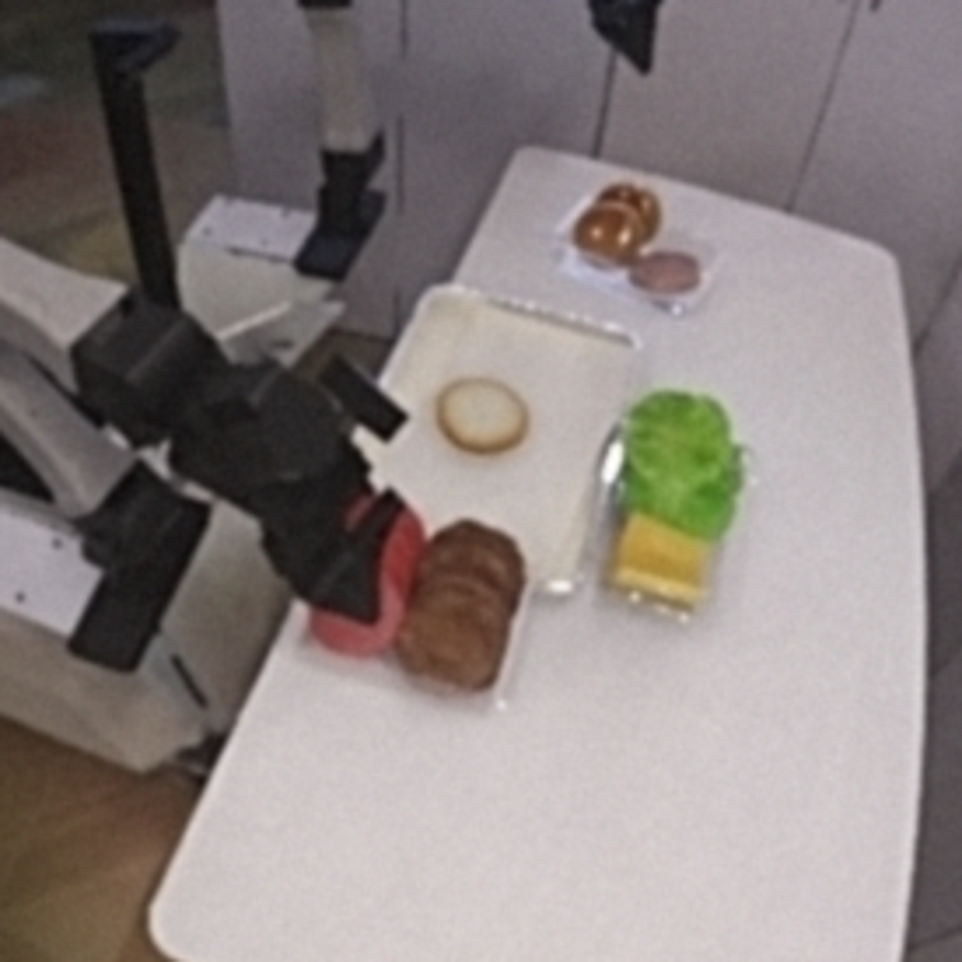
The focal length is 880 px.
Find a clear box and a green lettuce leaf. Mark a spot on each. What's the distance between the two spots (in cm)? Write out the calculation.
Clear box: pixel (729, 561), depth ≈ 78.9 cm
Green lettuce leaf: pixel (666, 435), depth ≈ 81.9 cm
Gap across the image ≈ 13.1 cm
Depth gap = 81.9 - 78.9 = 3.0 cm
Total distance = √(gap across the image² + depth gap²) = √(13.1² + 3.0²) = 13.4 cm
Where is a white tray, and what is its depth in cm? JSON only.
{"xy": [442, 334], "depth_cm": 99.6}
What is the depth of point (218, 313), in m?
1.194
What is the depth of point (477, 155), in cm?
167.1
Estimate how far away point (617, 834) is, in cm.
67.7
